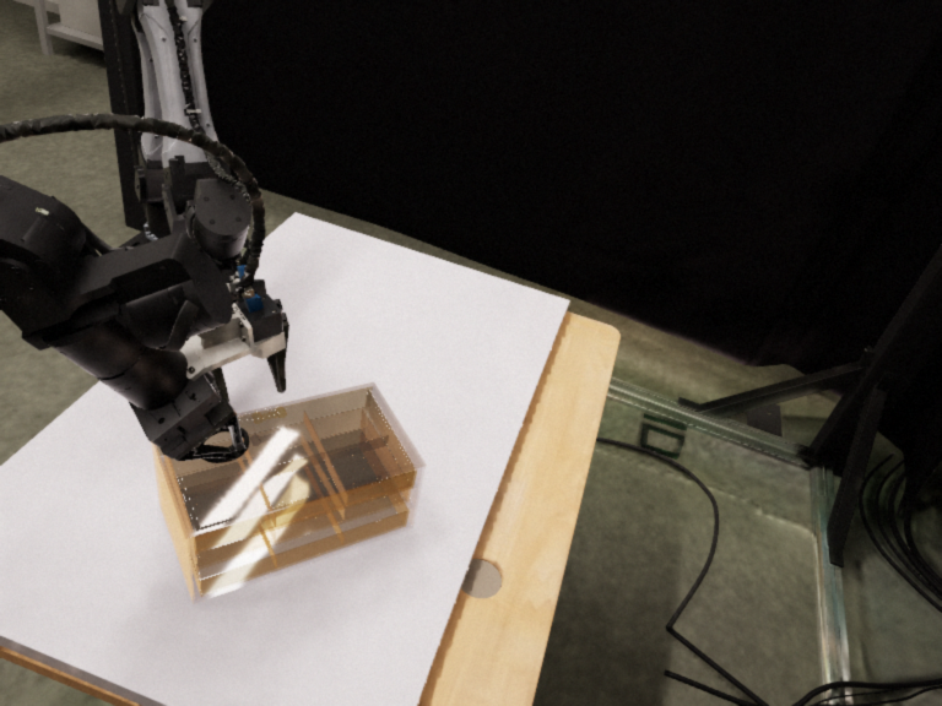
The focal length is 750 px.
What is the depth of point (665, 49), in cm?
164.0
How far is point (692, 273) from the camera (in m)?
1.916
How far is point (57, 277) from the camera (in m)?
0.498
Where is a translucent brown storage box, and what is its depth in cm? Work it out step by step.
Location: (290, 489)
Opposite edges: (167, 525), (411, 441)
Size in pixels = √((411 - 167)² + (525 - 441)²) = 258 px
Physical size ≈ 24.5 cm
Depth = focal length · physical size / size in pixels = 750 · 24.5 / 258 = 71.2 cm
